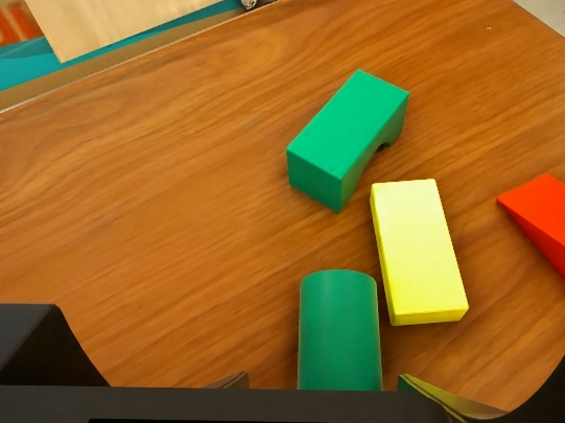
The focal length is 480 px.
Question: how much to move the arm left or right and up or down so it lines up with the green arch block at (375, 111)
(Unit: millimetres) Tell me briefly.
Answer: Jog 23 millimeters to the right and 56 millimeters up.

Question: How far back from the lens is pixel (555, 279), in millimetres? Tell me briefly.
Answer: It's 204 millimeters away.

Question: In the end effector's frame, what displacement reaches the yellow rectangular block at (419, 218), in millimetres? Tell me briefly.
Answer: That's 40 millimeters to the right, 21 millimeters up and 68 millimeters forward.

